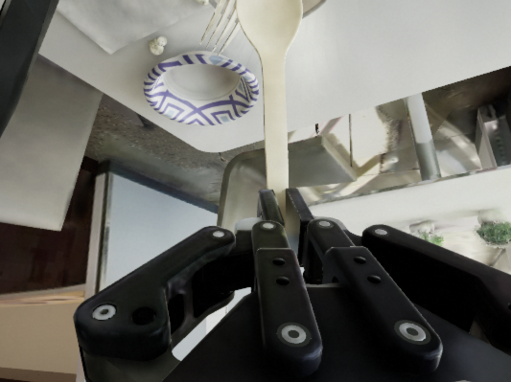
Tell me the horizontal and vertical moves to align the end effector with the beige fork near 227,11.
Answer:
Left: 2.1 centimeters, up: 9.5 centimeters.
Which side of the fingers is the empty blue patterned bowl near 210,78 on, and how far over?
Answer:
Left: 4.0 centimeters.
Give the depth of the beige fork near 227,11 relative to the camera.
Answer:
22.9 centimeters.
how far do the fingers have to go forward to get to the empty blue patterned bowl near 210,78
Answer:
34.4 centimeters.
